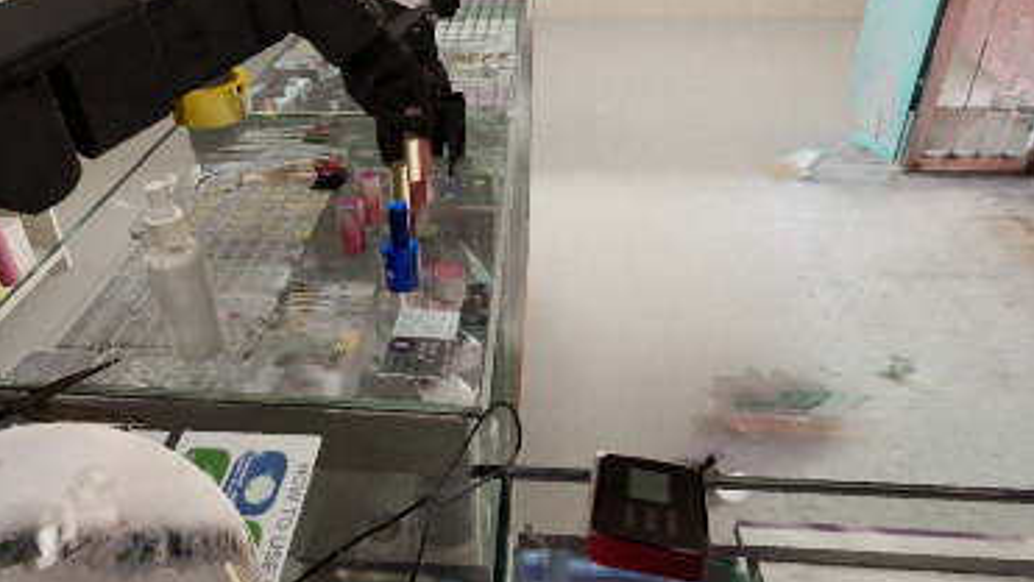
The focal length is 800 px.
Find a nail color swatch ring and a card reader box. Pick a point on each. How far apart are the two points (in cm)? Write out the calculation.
Nail color swatch ring: pixel (319, 168), depth ≈ 92.6 cm
Card reader box: pixel (647, 524), depth ≈ 46.8 cm
Gap in the image plane ≈ 39.3 cm
Depth gap = 92.6 − 46.8 = 45.8 cm
Straight-line distance = √(gap in the image plane² + depth gap²) = √(39.3² + 45.8²) = 60.4 cm
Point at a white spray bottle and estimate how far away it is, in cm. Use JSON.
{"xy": [193, 279], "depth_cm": 60.9}
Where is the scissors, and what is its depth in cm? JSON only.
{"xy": [32, 407], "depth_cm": 61.0}
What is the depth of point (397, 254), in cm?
69.8
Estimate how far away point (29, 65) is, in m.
0.525
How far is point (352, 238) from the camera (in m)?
0.764
